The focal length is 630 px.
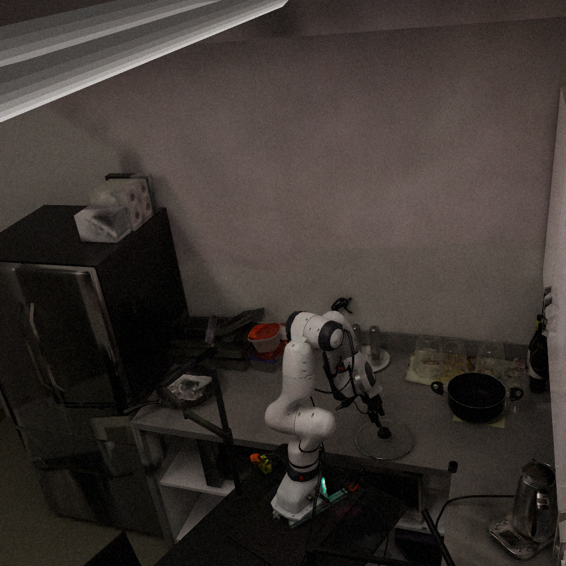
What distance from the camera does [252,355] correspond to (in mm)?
3172

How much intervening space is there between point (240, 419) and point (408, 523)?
866 mm

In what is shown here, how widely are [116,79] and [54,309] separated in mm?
1120

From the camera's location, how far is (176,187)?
3166mm

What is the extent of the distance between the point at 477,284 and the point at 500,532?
1.138m

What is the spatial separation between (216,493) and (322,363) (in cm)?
81.6

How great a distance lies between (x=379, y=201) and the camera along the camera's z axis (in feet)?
9.391

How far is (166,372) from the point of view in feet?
10.873

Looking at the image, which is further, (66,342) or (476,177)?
(66,342)

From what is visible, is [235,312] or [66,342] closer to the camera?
[66,342]

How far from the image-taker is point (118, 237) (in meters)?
2.885

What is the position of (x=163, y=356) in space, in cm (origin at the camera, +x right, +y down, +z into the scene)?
(-62.4, 38.2, 327.7)

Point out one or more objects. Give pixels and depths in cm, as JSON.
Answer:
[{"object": "wine bottle", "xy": [541, 362], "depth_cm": 272.4}, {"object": "dotted carton", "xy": [128, 194], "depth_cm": 291.5}, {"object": "fridge door", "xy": [67, 329], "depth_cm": 283.6}, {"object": "glass lid", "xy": [397, 433], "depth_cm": 264.4}]

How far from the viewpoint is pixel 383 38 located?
251.5 cm

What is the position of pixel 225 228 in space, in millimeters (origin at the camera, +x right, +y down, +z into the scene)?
(-291, -277, 3194)

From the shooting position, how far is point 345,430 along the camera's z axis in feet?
8.992

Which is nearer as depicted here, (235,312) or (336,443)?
(336,443)

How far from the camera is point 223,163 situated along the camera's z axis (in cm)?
301.5
